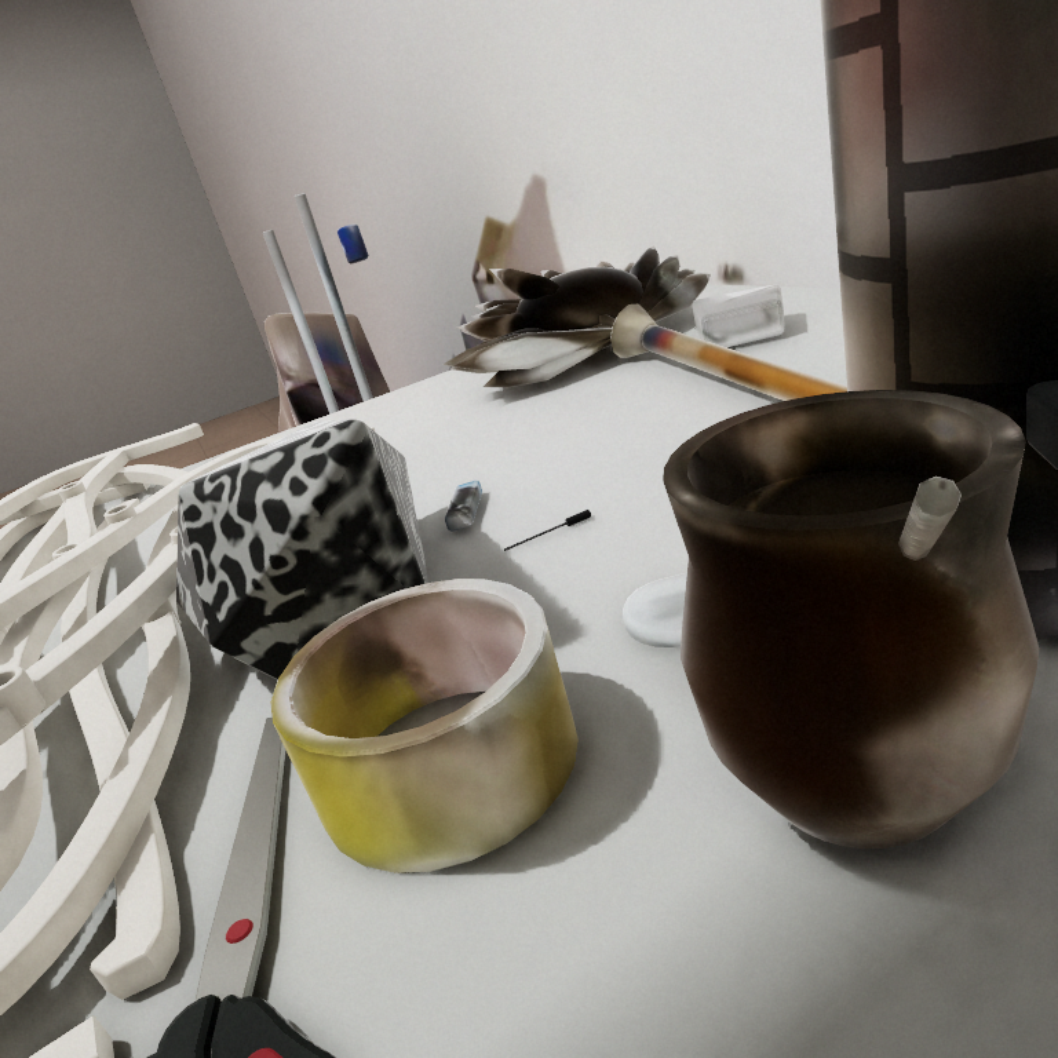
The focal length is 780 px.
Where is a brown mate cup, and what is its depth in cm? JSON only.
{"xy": [908, 655], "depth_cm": 16.2}
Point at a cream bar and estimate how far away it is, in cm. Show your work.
Position in the image: (148, 936)
Edge pixels: (116, 894), (178, 911)
Size in the image = √((178 − 116)² + (911 − 894)²) = 64 px
True size ≈ 2.0 cm
Depth = focal length × true size / size in the image = 780 × 2.0 / 64 = 24.4 cm
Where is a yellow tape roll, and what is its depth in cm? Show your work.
Position in the image: (518, 758)
Edge pixels: (304, 788), (557, 664)
Size in the image = √((557 − 304)² + (788 − 664)²) = 282 px
True size ≈ 8.4 cm
Depth = focal length × true size / size in the image = 780 × 8.4 / 282 = 23.2 cm
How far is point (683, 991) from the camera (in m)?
0.18
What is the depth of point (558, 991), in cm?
19.1
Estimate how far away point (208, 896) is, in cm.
24.6
